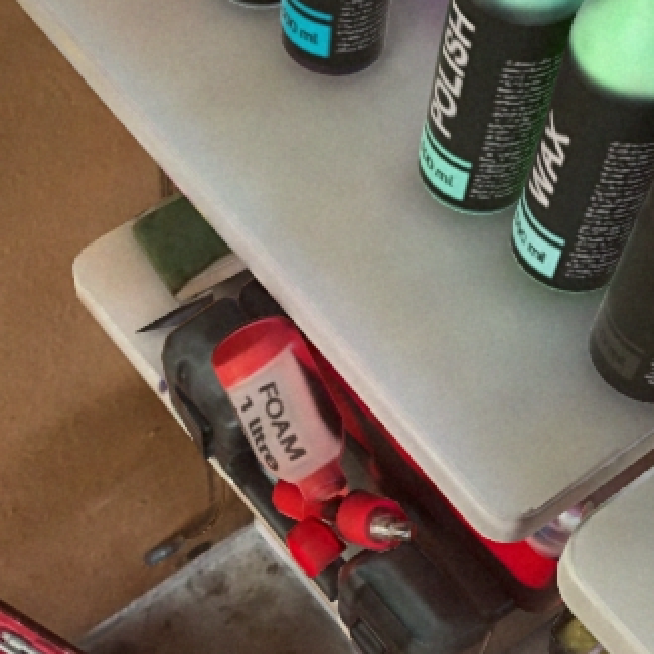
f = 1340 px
From the camera's viewpoint, the closer of the point at [580, 632] and the point at [576, 224] is the point at [576, 224].
From the lens, the point at [628, 373] is about 26.9 inches away.
The distance from the camera to the green bottle at [612, 137] comes out to 24.9 inches.
Measured from the camera, the point at [483, 164] is 28.5 inches away.
The photo places the point at [481, 135] at a depth of 27.8 inches.
From the viewpoint of this photo, the point at [560, 542] is 29.5 inches away.
The distance between the lens and the point at [489, 29] is 25.6 inches.
